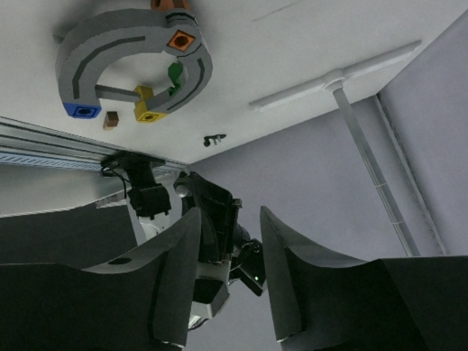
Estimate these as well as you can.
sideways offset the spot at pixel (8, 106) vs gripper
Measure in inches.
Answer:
left: 10.1
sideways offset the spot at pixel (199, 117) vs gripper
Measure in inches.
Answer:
left: 2.4
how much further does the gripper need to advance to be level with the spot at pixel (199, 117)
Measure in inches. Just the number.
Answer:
12.6
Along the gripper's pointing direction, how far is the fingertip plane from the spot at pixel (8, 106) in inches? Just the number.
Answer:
6.3
